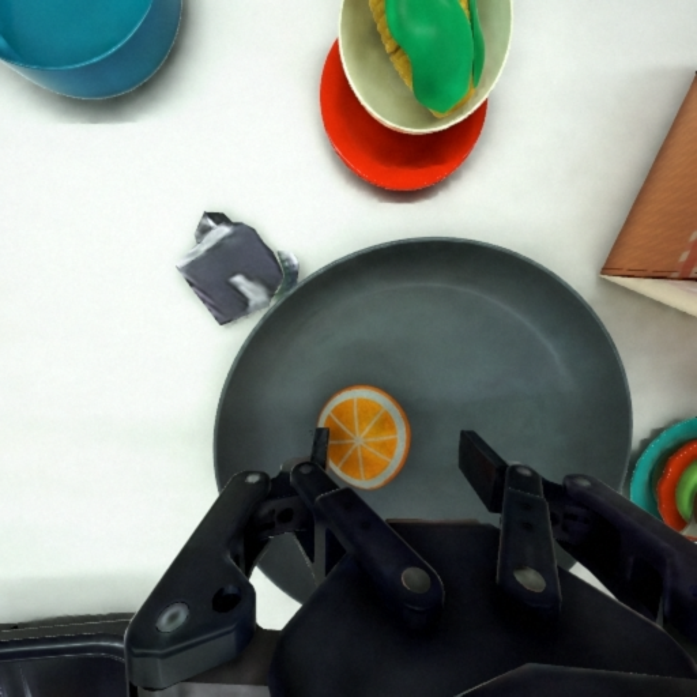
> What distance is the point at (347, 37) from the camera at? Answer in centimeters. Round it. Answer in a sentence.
That's 15 cm.
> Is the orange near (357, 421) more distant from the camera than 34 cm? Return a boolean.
false
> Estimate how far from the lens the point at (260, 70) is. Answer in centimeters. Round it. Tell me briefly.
Somewhere near 17 cm.
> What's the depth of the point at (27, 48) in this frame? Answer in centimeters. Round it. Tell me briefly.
Estimated at 16 cm.
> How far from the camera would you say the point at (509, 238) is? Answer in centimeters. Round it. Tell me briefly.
Somewhere near 20 cm.
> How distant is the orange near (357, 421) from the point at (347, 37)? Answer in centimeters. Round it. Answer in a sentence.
I'd say 20 cm.
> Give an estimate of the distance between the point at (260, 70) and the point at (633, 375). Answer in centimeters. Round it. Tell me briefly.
32 cm
